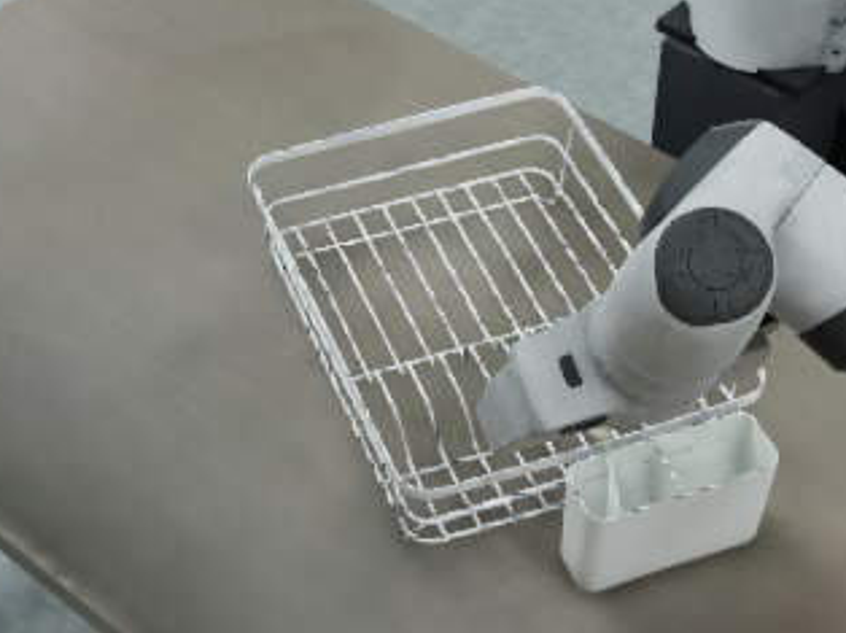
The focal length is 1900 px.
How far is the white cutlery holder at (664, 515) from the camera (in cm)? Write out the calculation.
Physical size ≈ 16.1 cm
Opposite edges: (563, 534), (775, 464)
Size in the image = √((775 - 563)² + (534 - 464)²) = 223 px
Distance = focal length × physical size / size in the image = 1900 × 16.1 / 223 = 137.2 cm
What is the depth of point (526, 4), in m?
3.223
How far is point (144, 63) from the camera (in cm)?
188.9
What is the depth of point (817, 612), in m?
1.385
